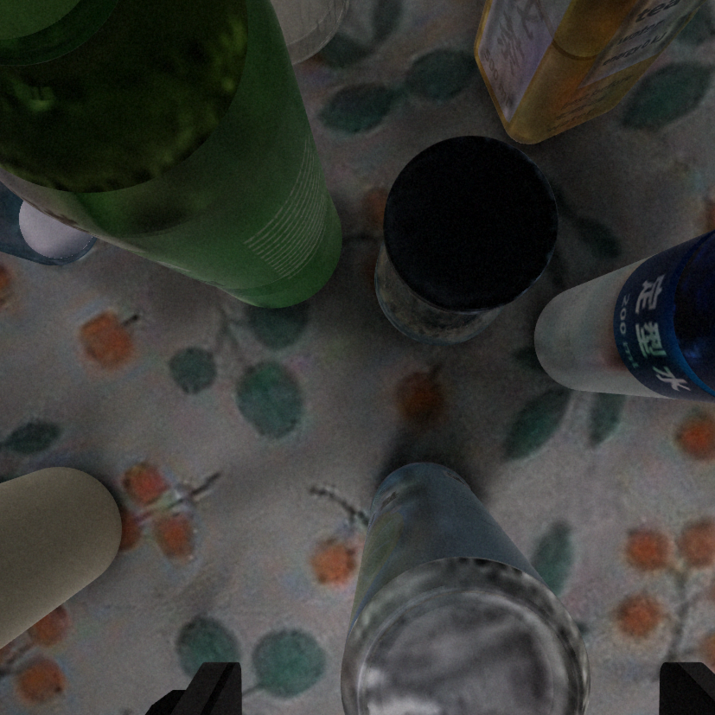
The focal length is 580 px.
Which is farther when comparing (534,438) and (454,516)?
(534,438)

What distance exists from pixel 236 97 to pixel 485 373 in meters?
0.19

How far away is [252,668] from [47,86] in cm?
26.0

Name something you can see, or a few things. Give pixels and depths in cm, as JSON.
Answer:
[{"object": "blue-capped white bottle", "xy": [629, 312], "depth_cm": 15.9}]

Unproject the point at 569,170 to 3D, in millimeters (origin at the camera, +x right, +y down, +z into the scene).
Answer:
(99, -87, 267)

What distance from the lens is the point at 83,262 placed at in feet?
0.91

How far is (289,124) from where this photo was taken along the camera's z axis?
12.4 cm

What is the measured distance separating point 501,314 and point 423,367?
0.144 ft

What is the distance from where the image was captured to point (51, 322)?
10.96 inches

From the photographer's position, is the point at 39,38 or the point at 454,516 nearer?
the point at 39,38

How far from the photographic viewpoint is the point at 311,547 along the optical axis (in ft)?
0.89

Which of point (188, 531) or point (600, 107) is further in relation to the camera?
point (188, 531)

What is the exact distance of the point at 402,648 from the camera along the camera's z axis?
122 mm

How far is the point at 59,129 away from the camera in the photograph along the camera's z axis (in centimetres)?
9.5

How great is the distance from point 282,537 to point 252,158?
200mm

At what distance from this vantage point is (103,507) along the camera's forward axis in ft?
0.86

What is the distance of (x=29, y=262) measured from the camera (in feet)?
0.92

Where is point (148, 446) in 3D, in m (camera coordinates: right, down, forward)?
(-0.098, 0.042, 0.275)
